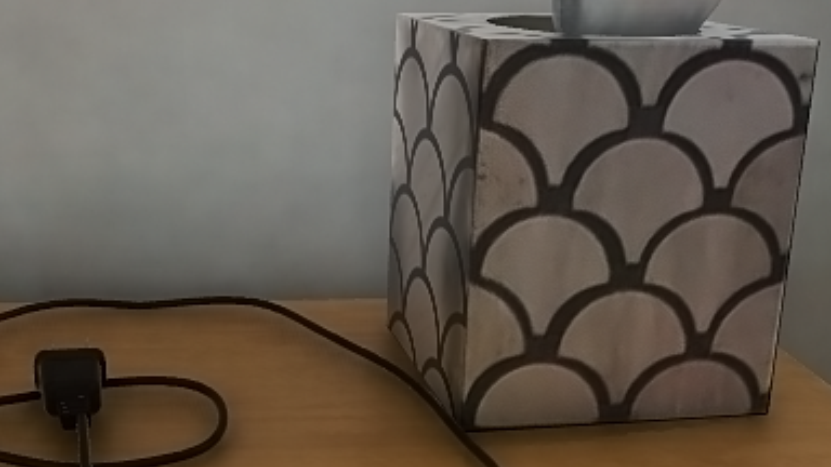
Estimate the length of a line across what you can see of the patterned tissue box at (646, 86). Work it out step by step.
True span ≈ 14.8 cm
Opposite edges: (394, 78), (813, 92)
Apparent span = sqrt((813 - 394)^2 + (92 - 78)^2) = 419 px
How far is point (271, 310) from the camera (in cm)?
47.9
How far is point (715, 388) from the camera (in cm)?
39.0
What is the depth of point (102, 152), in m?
0.534
